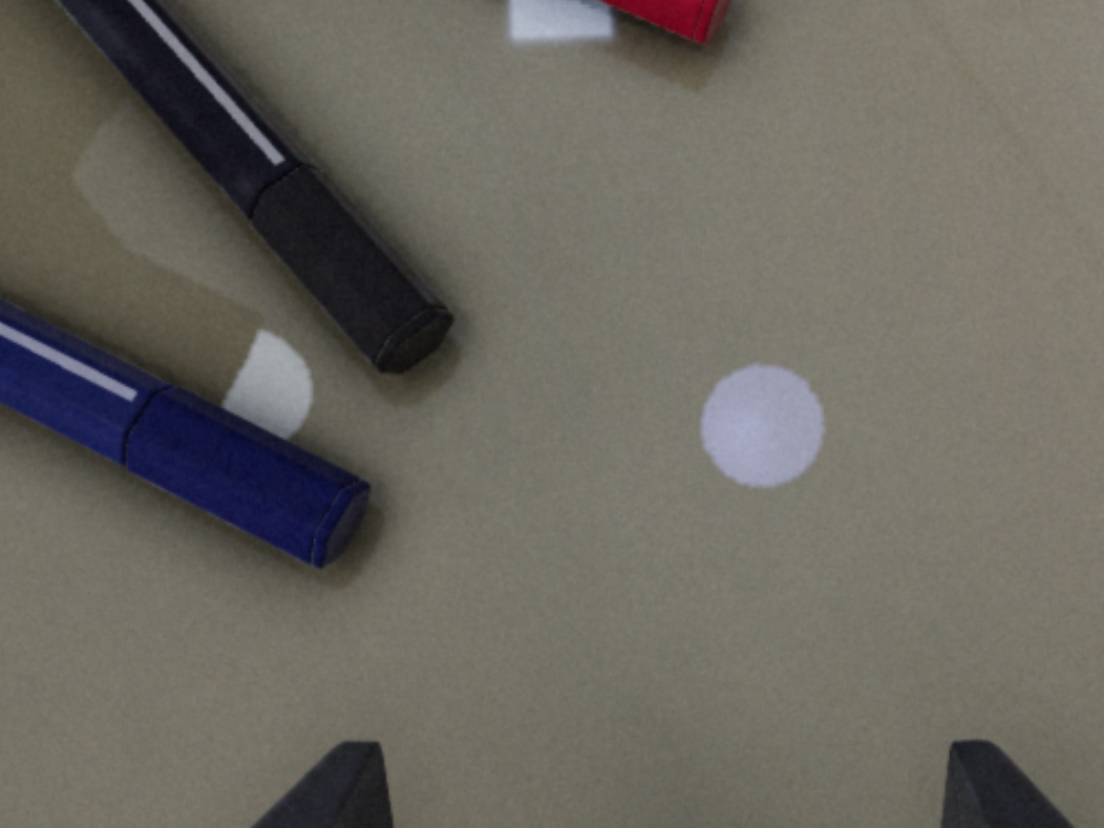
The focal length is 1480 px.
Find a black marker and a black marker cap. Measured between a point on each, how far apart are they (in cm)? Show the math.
Black marker: pixel (235, 140), depth: about 18.2 cm
Black marker cap: pixel (369, 308), depth: about 17.5 cm
Offset across the image: about 2.8 cm
Depth offset = 18.2 - 17.5 = 0.7 cm
Straight-line distance = sqrt(offset across the image^2 + depth offset^2) = sqrt(2.8^2 + 0.7^2) = 2.9 cm
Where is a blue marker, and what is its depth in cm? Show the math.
Position in the image: (73, 407)
Opposite edges: (34, 421), (77, 337)
Apparent size = sqrt((77 - 34)^2 + (421 - 337)^2) = 94 px
Real size: about 1.1 cm
Distance from the camera = focal length * real size / apparent size = 1480 * 1.1 / 94 = 17.3 cm
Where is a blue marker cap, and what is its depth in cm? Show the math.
Position in the image: (259, 497)
Opposite edges: (139, 421), (355, 531)
Apparent size = sqrt((355 - 139)^2 + (531 - 421)^2) = 242 px
Real size: about 2.7 cm
Distance from the camera = focal length * real size / apparent size = 1480 * 2.7 / 242 = 16.5 cm
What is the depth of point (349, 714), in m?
0.17
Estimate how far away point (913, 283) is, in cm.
19.3
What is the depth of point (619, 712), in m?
0.17
